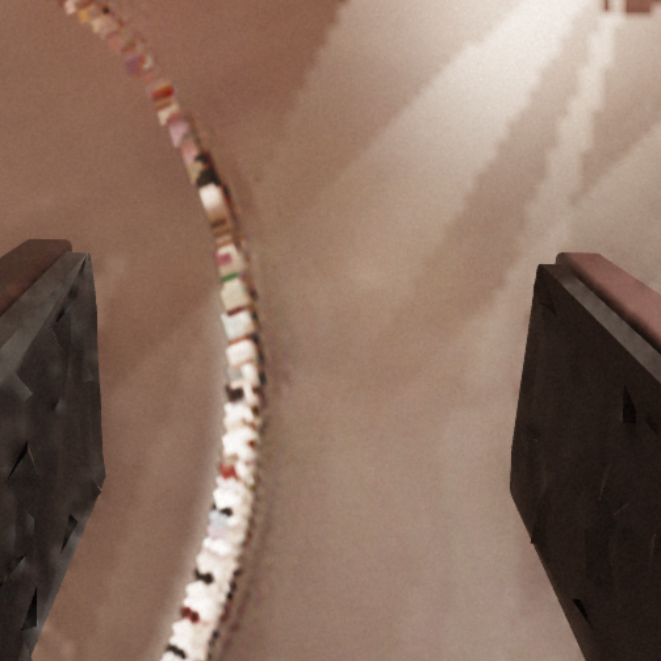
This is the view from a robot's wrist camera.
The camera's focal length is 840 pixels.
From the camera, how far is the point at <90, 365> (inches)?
3 inches
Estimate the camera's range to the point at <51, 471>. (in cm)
6 centimeters
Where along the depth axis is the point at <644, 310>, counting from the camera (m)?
0.06 meters
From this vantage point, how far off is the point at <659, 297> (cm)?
7 centimeters
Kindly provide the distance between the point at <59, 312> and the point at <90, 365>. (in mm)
10 millimeters
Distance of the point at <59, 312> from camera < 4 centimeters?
no
